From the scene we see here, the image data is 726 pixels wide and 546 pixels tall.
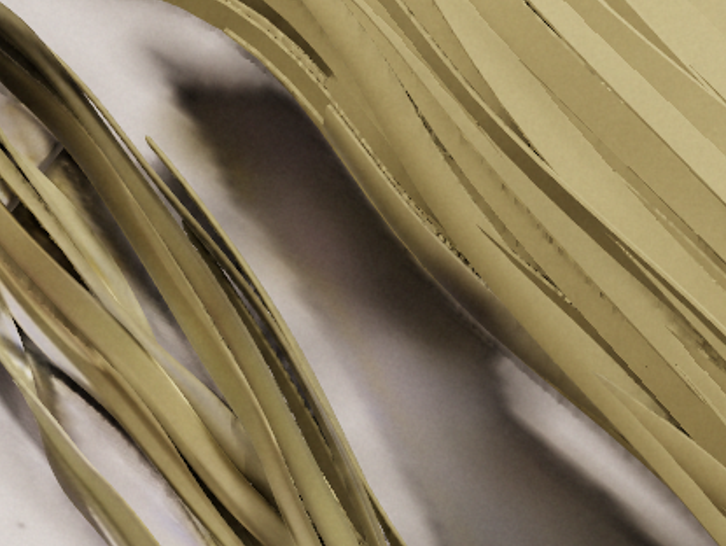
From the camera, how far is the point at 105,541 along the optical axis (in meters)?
1.131

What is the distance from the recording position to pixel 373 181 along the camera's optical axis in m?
1.230

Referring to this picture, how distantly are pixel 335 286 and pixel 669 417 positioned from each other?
18.8cm

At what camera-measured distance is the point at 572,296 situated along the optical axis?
1.166m

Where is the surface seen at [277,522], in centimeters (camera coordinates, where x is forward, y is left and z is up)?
(113.1, 4.1, -12.0)

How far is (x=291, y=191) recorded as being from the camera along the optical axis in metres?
1.247

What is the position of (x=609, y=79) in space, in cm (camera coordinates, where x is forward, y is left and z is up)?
(113.1, -12.0, 9.4)

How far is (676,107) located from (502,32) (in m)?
0.096

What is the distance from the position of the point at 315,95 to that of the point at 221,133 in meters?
0.055

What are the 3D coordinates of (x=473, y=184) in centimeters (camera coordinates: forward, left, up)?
(117.8, -5.6, 4.5)

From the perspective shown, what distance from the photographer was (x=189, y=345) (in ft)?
3.925

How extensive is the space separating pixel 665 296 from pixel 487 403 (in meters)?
0.118

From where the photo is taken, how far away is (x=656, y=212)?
44.77 inches

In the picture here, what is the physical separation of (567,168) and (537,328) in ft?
0.289

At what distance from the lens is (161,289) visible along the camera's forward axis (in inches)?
46.89

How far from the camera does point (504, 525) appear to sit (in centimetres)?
116.6

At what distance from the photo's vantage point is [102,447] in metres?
1.164

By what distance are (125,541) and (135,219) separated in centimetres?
17.2
